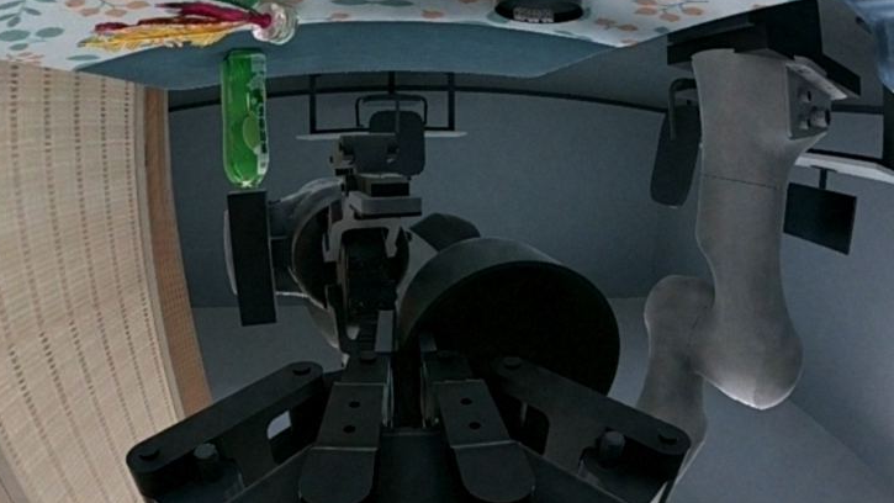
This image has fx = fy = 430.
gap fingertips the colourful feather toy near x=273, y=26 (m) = 0.348
